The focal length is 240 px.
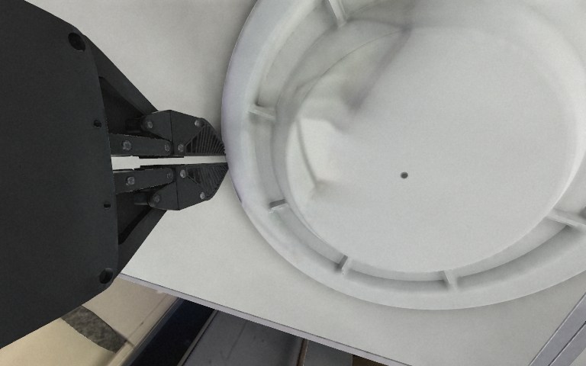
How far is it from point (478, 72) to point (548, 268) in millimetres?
139

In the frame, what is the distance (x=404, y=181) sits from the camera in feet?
0.438

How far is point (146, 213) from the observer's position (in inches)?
4.44

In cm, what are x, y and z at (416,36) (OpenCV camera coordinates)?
(5.5, -6.6, 10.6)

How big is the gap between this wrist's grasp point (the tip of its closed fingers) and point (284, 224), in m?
0.077

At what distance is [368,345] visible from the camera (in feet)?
0.812

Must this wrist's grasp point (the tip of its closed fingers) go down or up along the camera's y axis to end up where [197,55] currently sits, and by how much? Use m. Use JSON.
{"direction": "up", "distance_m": 0.081}

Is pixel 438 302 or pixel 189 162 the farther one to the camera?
pixel 189 162

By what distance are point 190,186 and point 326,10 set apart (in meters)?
0.129

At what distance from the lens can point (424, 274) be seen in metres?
0.185

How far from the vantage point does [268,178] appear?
19.2cm

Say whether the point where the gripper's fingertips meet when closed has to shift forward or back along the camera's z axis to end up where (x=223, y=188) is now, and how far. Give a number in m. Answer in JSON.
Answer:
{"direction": "forward", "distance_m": 0.023}

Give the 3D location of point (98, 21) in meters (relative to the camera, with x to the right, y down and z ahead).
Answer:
(-0.155, -0.128, 0.188)

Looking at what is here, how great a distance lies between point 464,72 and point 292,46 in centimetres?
9.5

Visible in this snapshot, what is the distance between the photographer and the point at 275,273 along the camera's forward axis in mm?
244

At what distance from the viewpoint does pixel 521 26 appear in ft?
0.337

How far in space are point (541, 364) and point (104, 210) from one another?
0.321m

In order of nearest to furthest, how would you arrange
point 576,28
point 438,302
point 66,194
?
1. point 66,194
2. point 576,28
3. point 438,302

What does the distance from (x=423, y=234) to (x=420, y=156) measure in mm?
50

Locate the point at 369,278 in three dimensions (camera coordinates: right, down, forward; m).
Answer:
(0.066, 0.082, 0.201)

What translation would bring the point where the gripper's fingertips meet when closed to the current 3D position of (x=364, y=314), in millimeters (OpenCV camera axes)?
(135, 143, 34)

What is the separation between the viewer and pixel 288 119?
5.69 inches

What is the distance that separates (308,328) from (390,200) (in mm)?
201

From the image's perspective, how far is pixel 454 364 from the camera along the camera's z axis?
8.78 inches

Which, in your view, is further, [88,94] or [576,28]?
[576,28]

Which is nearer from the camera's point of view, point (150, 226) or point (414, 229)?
point (150, 226)

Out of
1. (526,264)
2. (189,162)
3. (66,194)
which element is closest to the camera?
(66,194)
